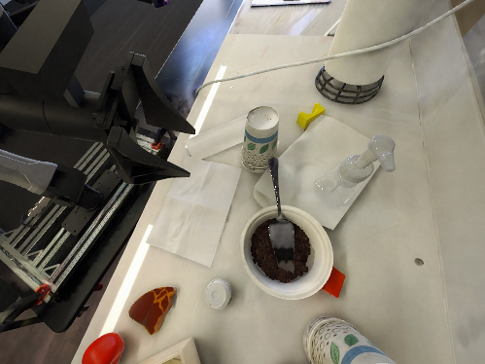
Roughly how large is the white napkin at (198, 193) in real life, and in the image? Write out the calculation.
True size ≈ 23.3 cm
Edge pixels: (178, 254), (209, 161)
Size in pixels = √((209 − 178)² + (254 − 161)²) = 98 px
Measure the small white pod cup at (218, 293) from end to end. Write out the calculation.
True size ≈ 5.4 cm
Edge pixels: (218, 278), (218, 309)
Size in pixels = 309 − 278 = 31 px
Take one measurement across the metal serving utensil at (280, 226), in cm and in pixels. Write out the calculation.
True size ≈ 21.0 cm
Edge pixels: (269, 158), (288, 270)
Size in pixels = √((288 − 269)² + (270 − 158)²) = 114 px
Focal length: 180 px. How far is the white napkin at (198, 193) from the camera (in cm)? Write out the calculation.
Depth = focal length × true size ÷ size in pixels = 180 × 23.3 ÷ 98 = 42.8 cm
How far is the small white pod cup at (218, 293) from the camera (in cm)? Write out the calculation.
Depth = focal length × true size ÷ size in pixels = 180 × 5.4 ÷ 31 = 31.4 cm
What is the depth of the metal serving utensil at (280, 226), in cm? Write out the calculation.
Depth = focal length × true size ÷ size in pixels = 180 × 21.0 ÷ 114 = 33.2 cm
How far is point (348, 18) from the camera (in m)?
0.39
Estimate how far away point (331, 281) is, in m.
0.31
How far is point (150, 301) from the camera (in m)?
0.35
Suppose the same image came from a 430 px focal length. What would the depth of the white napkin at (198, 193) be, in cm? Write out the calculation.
Depth = focal length × true size ÷ size in pixels = 430 × 23.3 ÷ 98 = 102.2 cm
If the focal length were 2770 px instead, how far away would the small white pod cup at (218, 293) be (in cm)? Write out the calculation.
Depth = focal length × true size ÷ size in pixels = 2770 × 5.4 ÷ 31 = 482.5 cm
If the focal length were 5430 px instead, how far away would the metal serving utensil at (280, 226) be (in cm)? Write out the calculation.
Depth = focal length × true size ÷ size in pixels = 5430 × 21.0 ÷ 114 = 1000.3 cm
